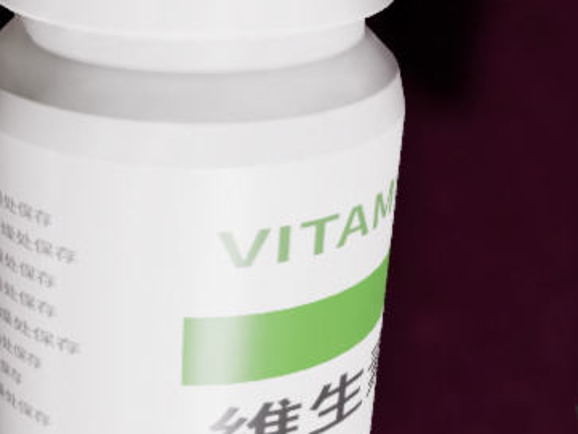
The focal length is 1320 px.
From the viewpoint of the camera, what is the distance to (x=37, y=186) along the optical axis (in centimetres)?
9.3

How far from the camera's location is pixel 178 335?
0.309 ft

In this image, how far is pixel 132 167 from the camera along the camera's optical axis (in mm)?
89

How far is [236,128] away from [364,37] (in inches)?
0.64

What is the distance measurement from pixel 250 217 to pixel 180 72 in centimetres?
1.1

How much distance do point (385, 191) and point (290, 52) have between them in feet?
0.05

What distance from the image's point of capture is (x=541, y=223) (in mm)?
124

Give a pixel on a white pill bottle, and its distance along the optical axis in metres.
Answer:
(154,327), 0.094 metres

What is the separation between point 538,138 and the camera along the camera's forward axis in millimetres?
121

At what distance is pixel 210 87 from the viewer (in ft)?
0.29

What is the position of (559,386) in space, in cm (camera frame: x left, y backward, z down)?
(-2.6, -13.0, 1.6)

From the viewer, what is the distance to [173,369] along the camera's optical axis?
3.75 inches

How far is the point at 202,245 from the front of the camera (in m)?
0.09

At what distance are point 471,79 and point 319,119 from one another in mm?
31

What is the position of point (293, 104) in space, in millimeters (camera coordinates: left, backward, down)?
(0, -91, -8)
